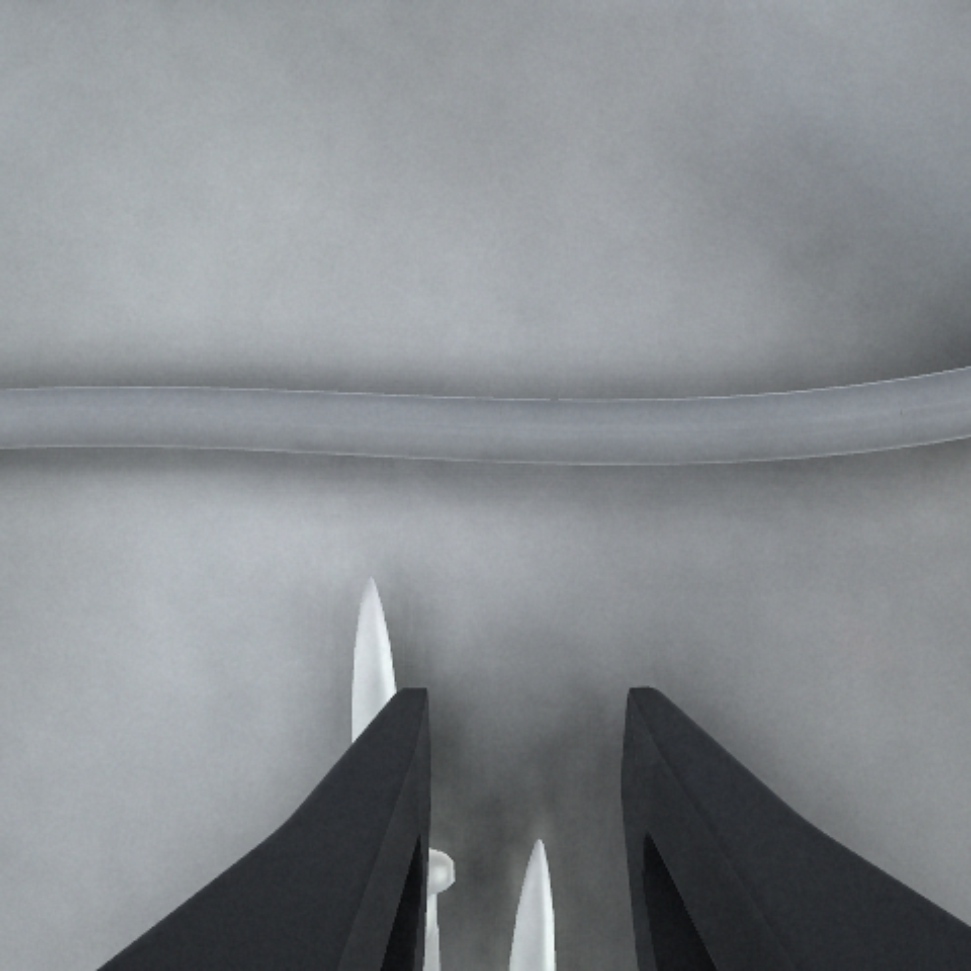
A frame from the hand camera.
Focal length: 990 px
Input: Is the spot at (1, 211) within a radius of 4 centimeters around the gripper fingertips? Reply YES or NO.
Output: NO
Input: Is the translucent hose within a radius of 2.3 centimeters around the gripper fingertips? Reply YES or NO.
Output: NO
